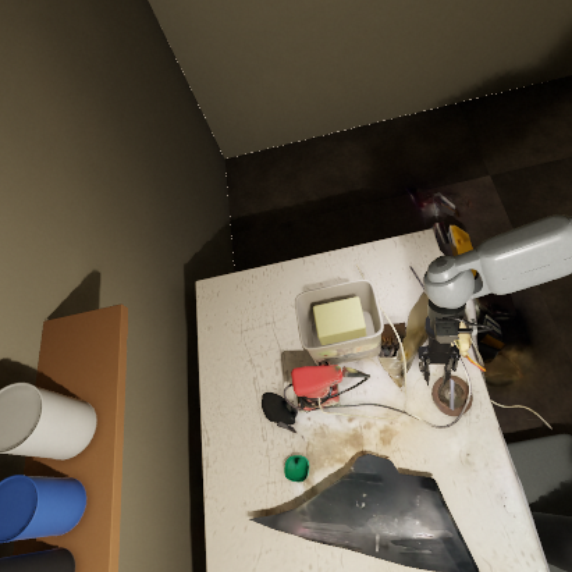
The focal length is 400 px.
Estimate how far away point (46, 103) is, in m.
0.911
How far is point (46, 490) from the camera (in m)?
0.557
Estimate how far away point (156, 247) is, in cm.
131.8
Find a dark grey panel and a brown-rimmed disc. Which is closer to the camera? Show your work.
Dark grey panel: pixel (377, 500), depth ≈ 87.9 cm
Brown-rimmed disc: pixel (458, 388), depth ≈ 101.7 cm
Comparison: 87.9 < 101.7
Closer to the camera: dark grey panel
